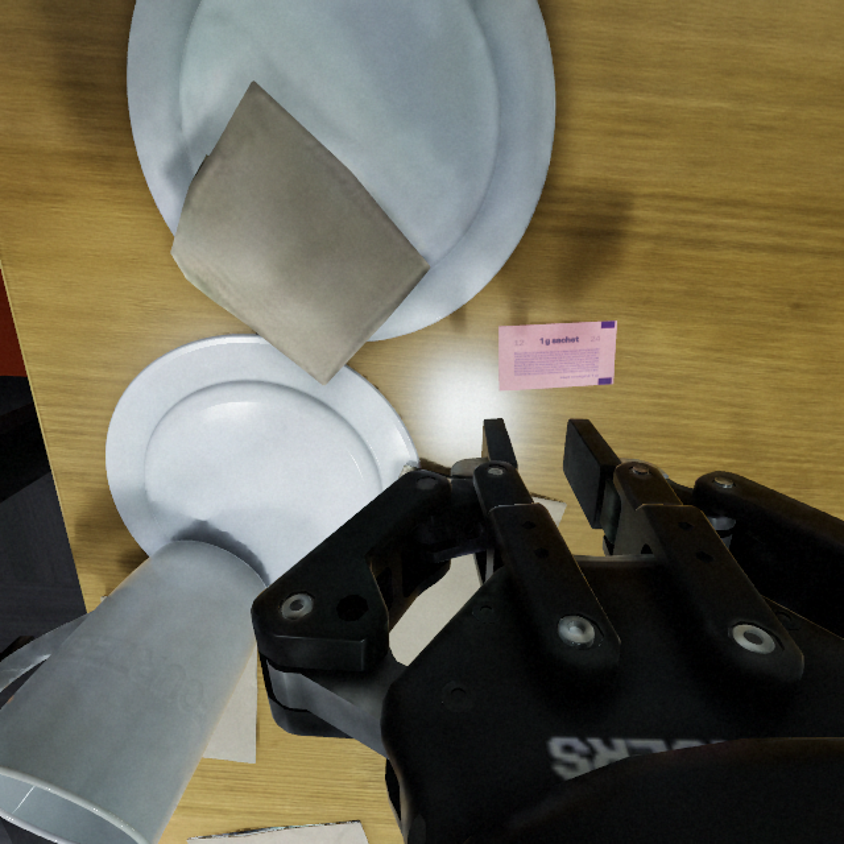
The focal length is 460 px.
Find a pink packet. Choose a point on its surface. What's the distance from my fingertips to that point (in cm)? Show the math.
Where the fingertips would meet: at (533, 442), depth ≈ 16.8 cm
Pink packet: at (521, 363), depth ≈ 24.5 cm
Forward = object depth − fingertip depth = 24.5 − 16.8 = 7.7 cm
Right of the fingertips ≈ 1.2 cm
Down from the fingertips ≈ -3.8 cm
Distance = √(forward² + right² + down²) = √(7.7² + 1.2² + (-3.8)²) = 8.7 cm
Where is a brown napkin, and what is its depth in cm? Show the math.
Position in the image: (244, 252)
Edge pixels: (221, 305), (349, 168)
Apparent size = √((349 − 221)² + (305 − 168)²) = 187 px
Physical size ≈ 9.1 cm
Distance from the camera = focal length × physical size / apparent size = 460 × 9.1 / 187 = 22.4 cm
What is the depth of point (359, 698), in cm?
7.4
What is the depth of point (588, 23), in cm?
19.3
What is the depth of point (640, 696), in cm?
6.6
